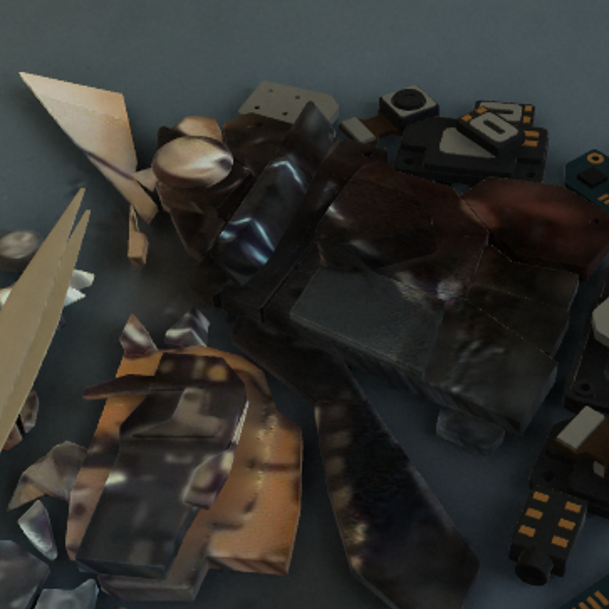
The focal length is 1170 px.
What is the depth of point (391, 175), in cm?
20.2
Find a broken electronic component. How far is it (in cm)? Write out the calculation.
Location: (168, 450)
Endpoints: (80, 470), (301, 477)
Span in pixels = √((301 - 80)² + (477 - 470)²) = 221 px
True span ≈ 3.1 cm
Depth = focal length × true span / span in pixels = 1170 × 3.1 / 221 = 16.4 cm
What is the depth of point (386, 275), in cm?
19.3
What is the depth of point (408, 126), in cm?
22.4
